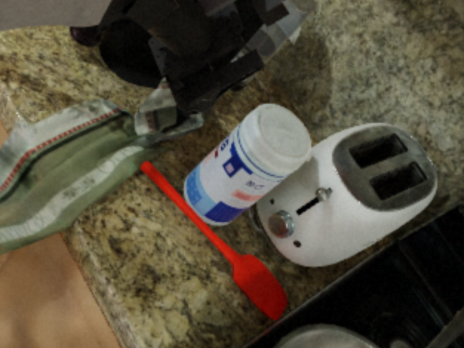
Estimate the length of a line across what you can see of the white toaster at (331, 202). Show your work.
Physical size ~ 31.8 cm
Edges: (269, 244), (419, 145)
Size in the image = sqrt((419 - 269)**2 + (244 - 145)**2) = 180 px
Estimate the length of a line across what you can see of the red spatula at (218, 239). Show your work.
Physical size ~ 31.9 cm
Edges: (148, 161), (283, 311)
Size in the image = sqrt((283 - 148)**2 + (311 - 161)**2) = 202 px
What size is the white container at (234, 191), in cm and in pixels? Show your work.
Physical size ~ 22.8 cm
Edges: (190, 206), (300, 119)
Size in the image = sqrt((300 - 190)**2 + (206 - 119)**2) = 140 px
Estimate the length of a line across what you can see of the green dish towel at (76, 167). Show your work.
Physical size ~ 15.5 cm
Edges: (40, 121), (100, 198)
Size in the image = sqrt((100 - 40)**2 + (198 - 121)**2) = 98 px
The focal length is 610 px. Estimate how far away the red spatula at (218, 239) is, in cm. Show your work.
Distance from the camera = focal length * physical size / size in the image = 610 * 31.9 / 202 = 96.3 cm
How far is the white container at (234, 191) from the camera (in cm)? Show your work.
Distance from the camera = focal length * physical size / size in the image = 610 * 22.8 / 140 = 99.3 cm
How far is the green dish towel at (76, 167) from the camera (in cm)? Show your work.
Distance from the camera = focal length * physical size / size in the image = 610 * 15.5 / 98 = 96.5 cm
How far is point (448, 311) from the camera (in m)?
1.051
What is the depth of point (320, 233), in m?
0.953
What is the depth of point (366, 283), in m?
1.021
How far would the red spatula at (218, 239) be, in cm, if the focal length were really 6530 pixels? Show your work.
Distance from the camera = focal length * physical size / size in the image = 6530 * 31.9 / 202 = 1031.2 cm
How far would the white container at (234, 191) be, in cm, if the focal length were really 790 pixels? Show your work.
Distance from the camera = focal length * physical size / size in the image = 790 * 22.8 / 140 = 128.7 cm
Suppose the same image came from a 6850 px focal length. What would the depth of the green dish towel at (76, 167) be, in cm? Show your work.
Distance from the camera = focal length * physical size / size in the image = 6850 * 15.5 / 98 = 1083.4 cm
